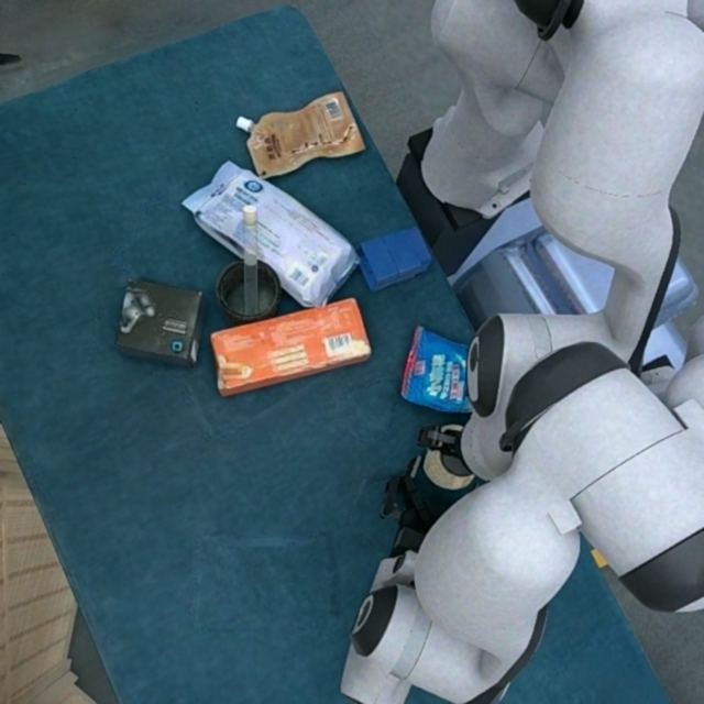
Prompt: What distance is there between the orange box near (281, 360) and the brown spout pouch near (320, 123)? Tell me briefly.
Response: Straight line: 406 millimeters.

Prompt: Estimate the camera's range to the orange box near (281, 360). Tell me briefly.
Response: Depth: 1064 millimeters.

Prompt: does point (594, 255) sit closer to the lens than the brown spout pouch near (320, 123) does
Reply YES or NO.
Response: YES

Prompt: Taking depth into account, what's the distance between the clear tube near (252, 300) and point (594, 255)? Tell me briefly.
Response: Roughly 582 millimeters in a straight line.

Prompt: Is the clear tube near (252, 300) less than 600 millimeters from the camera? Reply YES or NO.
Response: NO

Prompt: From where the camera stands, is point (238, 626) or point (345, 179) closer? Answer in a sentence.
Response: Point (238, 626) is closest.

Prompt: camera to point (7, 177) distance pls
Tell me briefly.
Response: Estimated at 1133 millimeters.

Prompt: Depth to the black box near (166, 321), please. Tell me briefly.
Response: Close to 1038 millimeters.

